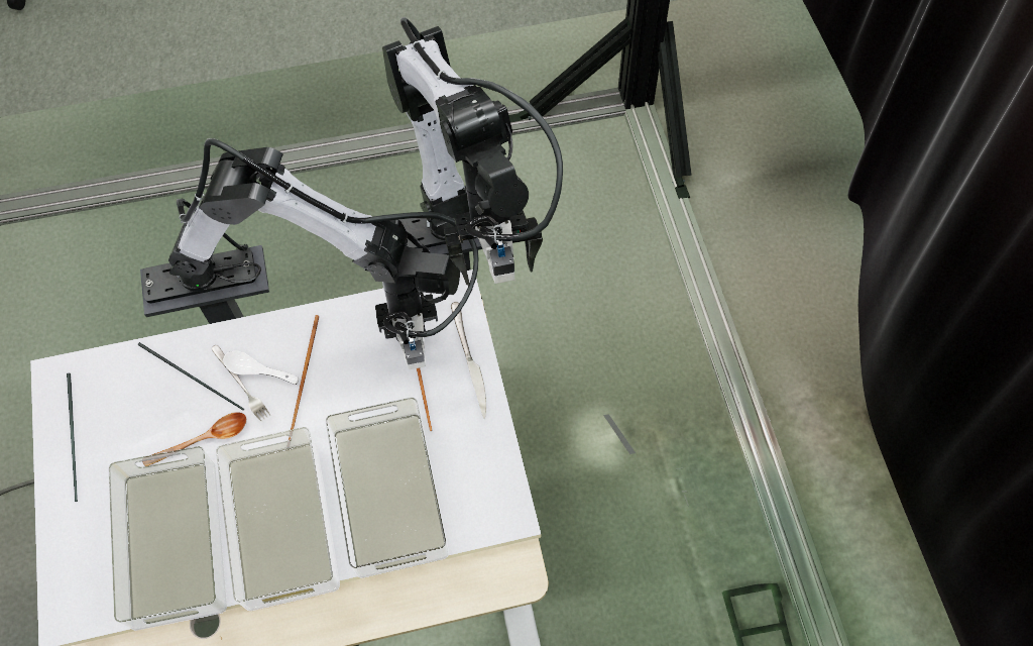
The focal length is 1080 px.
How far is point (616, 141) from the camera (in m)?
2.888
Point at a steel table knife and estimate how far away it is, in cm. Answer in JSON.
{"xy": [479, 391], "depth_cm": 186.1}
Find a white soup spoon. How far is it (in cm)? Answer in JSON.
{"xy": [240, 359], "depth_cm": 188.9}
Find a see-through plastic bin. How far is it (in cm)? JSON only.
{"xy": [282, 490], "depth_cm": 178.8}
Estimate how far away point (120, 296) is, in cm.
267.2
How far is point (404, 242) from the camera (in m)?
1.711
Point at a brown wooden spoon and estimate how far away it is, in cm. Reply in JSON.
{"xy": [220, 429], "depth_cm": 183.6}
